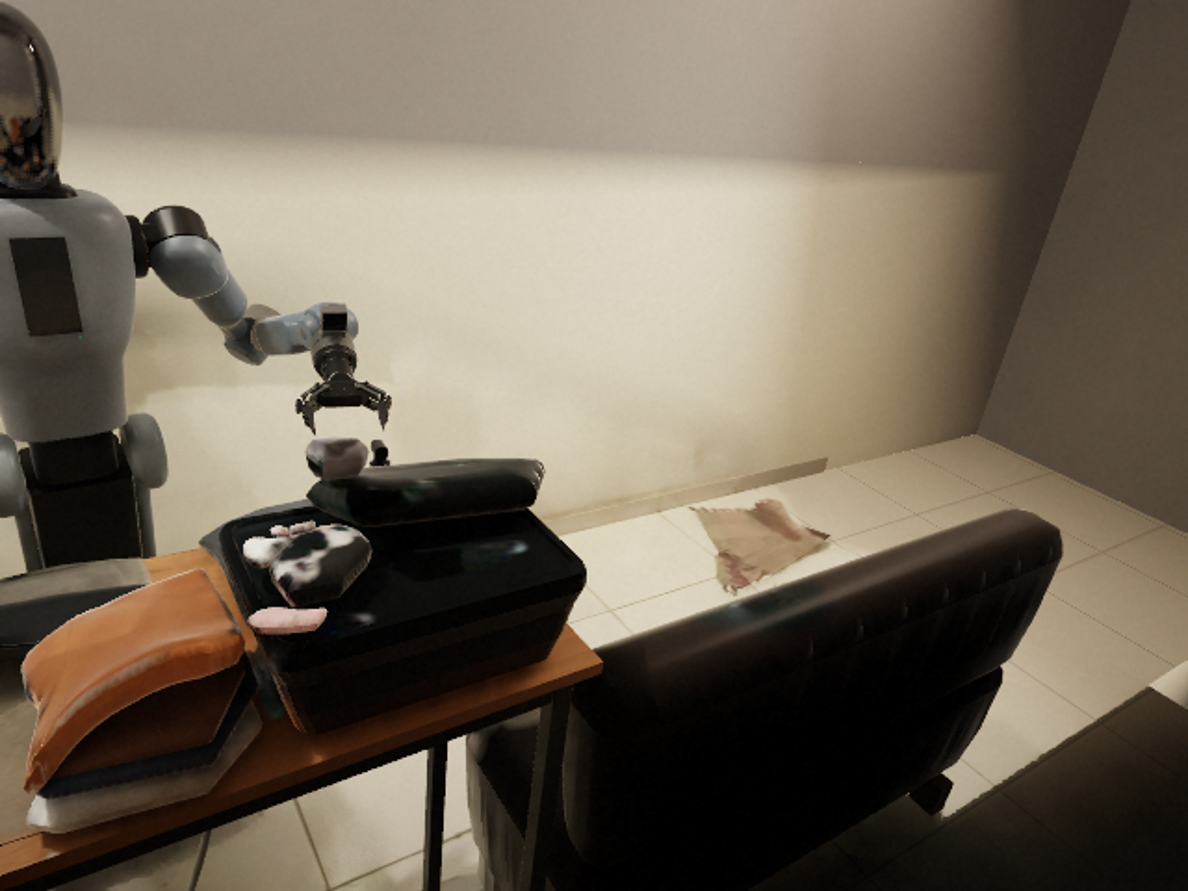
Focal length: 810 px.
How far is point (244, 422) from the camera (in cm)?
216.0
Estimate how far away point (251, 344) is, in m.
1.69
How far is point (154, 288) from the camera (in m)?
1.91
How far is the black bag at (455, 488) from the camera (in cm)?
96.4
